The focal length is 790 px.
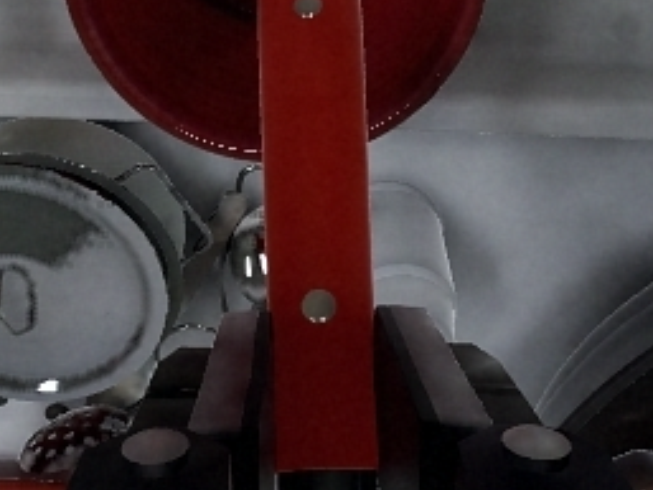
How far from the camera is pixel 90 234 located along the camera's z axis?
0.250 meters

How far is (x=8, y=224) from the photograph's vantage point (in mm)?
245

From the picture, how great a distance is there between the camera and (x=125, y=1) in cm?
18.4

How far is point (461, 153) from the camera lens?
0.936ft

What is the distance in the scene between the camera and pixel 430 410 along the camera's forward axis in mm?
74

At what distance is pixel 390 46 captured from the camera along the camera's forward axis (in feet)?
0.651

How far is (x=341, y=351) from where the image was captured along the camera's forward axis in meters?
0.105

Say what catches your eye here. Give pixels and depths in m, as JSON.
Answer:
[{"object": "red handled knife", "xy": [326, 323], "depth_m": 0.106}]

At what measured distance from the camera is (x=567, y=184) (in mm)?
295
